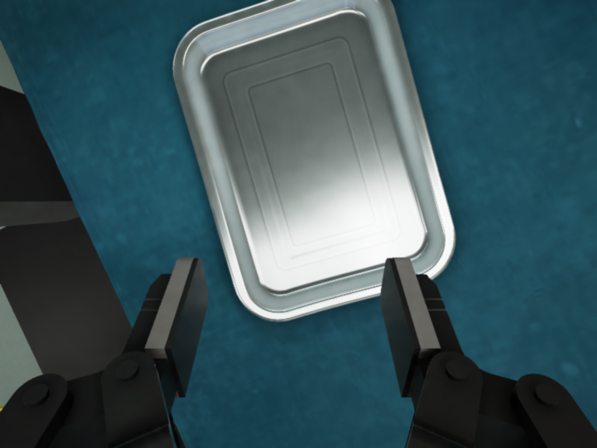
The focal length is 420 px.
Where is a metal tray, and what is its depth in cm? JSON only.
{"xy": [324, 89], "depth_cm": 35.7}
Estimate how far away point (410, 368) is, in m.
0.109
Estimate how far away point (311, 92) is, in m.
0.358
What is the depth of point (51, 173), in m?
0.534
